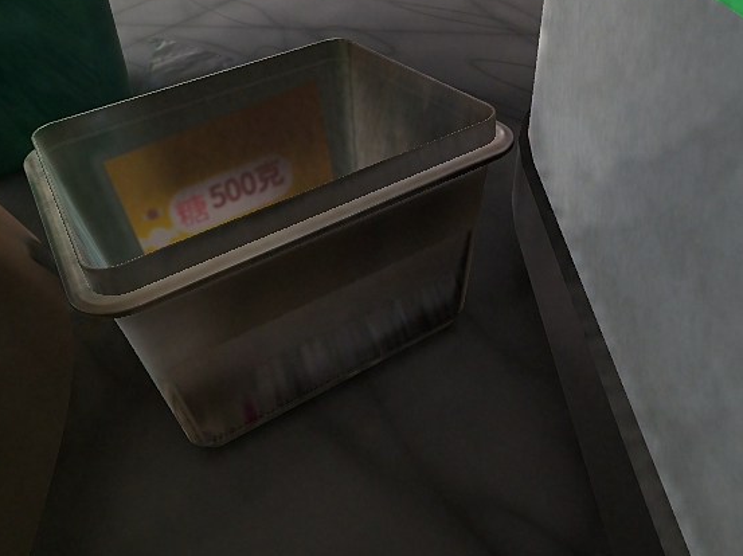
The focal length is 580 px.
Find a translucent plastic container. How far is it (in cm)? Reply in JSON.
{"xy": [273, 194], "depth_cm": 38.1}
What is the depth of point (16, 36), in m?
0.484
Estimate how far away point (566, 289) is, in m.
0.227
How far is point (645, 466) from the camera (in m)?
0.166
